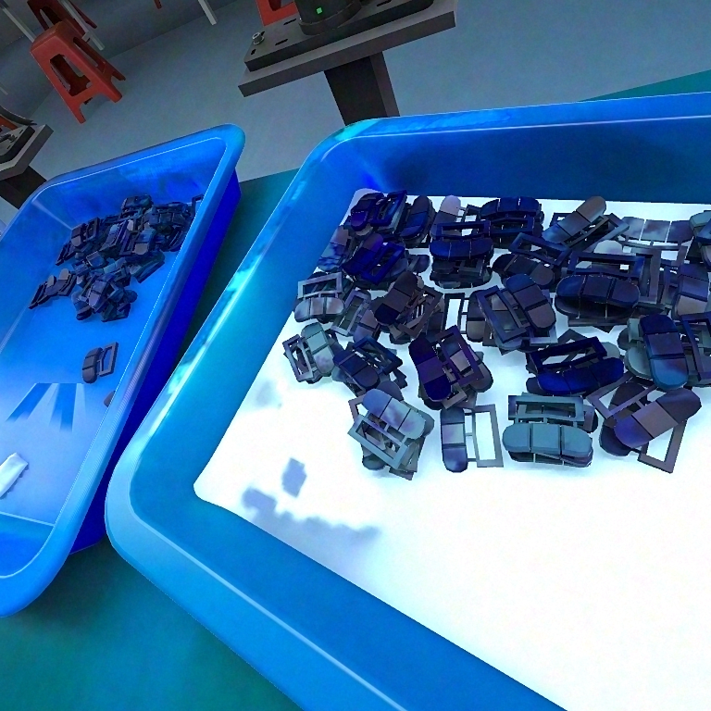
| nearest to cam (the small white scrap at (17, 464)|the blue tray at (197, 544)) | The blue tray |
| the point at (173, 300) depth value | 0.23 m |
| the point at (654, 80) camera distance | 1.18 m |
